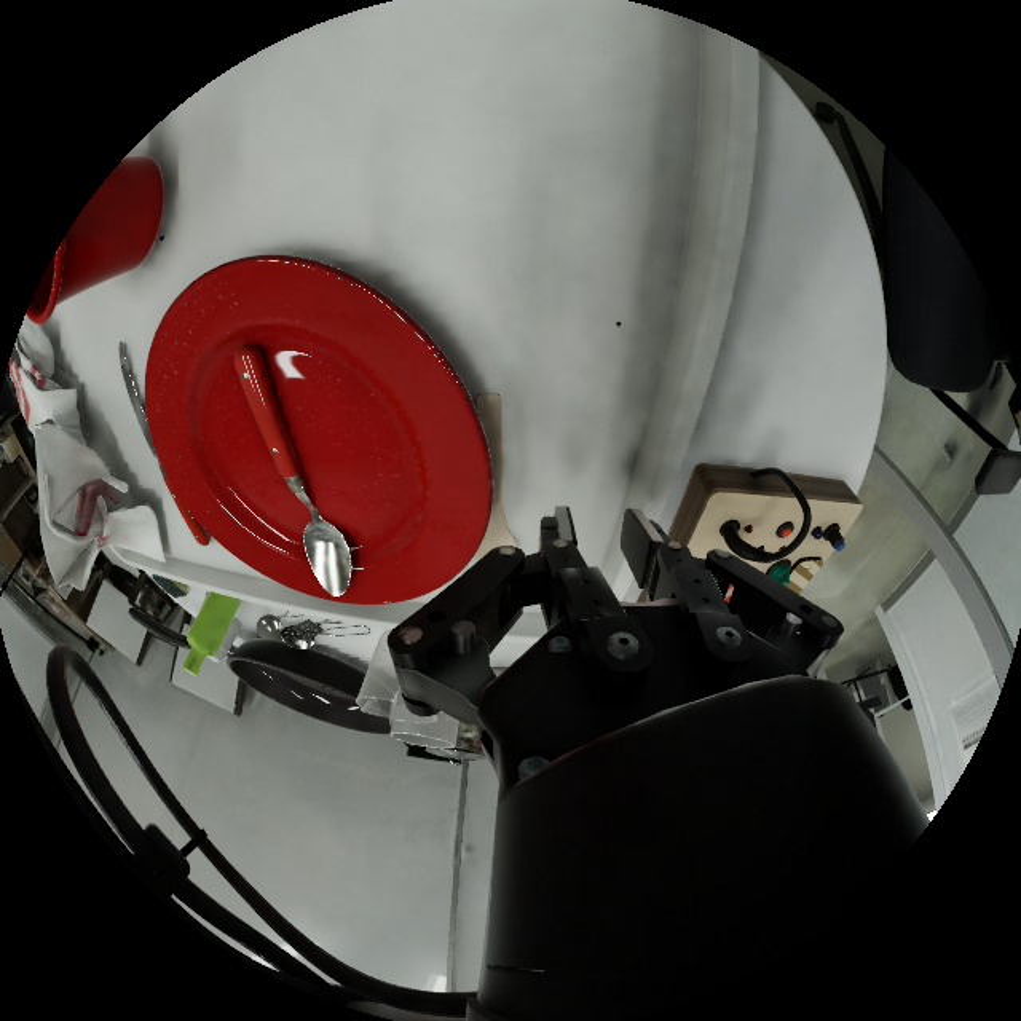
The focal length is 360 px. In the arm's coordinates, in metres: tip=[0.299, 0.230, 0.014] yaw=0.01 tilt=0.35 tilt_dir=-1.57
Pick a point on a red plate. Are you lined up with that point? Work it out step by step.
Red plate: at (393, 482)
Going straight down, the gripper lands at: (584, 471)
Error right in the image ≈ -0.114 m
Error up in the image ≈ -0.011 m
Image right, in the arm's axes = (cos(yaw), sin(yaw)) = (cos(0.01), sin(0.01)) = (1.000, 0.010)
Image up, in the arm's axes = (-sin(yaw), cos(yaw)) = (-0.010, 1.000)
Move = error right × image right + error up × image up = -0.114 × (1.000, 0.010) + (-0.011) × (-0.010, 1.000) = (-0.114, -0.012) m
Goal = tip + move = (0.299, 0.230) + (-0.114, -0.012) = (0.185, 0.218) m
Distance to move = √((-0.114)² + (-0.012)²) = 0.115 m
Lined up (within 0.02 m)? 0.115 ≥ 0.02, so no
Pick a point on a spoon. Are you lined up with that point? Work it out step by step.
Spoon: at (327, 554)
Going straight down, the gripper lands at: (584, 471)
Error right in the image ≈ -0.183 m
Error up in the image ≈ -0.076 m
Image right, in the arm's axes = (cos(yaw), sin(yaw)) = (cos(0.01), sin(0.01)) = (1.000, 0.010)
Image up, in the arm's axes = (-sin(yaw), cos(yaw)) = (-0.010, 1.000)
Move = error right × image right + error up × image up = -0.183 × (1.000, 0.010) + (-0.076) × (-0.010, 1.000) = (-0.182, -0.078) m
Goal = tip + move = (0.299, 0.230) + (-0.182, -0.078) = (0.117, 0.152) m
Distance to move = √((-0.182)² + (-0.078)²) = 0.198 m
Lined up (within 0.02 m)? 0.198 ≥ 0.02, so no
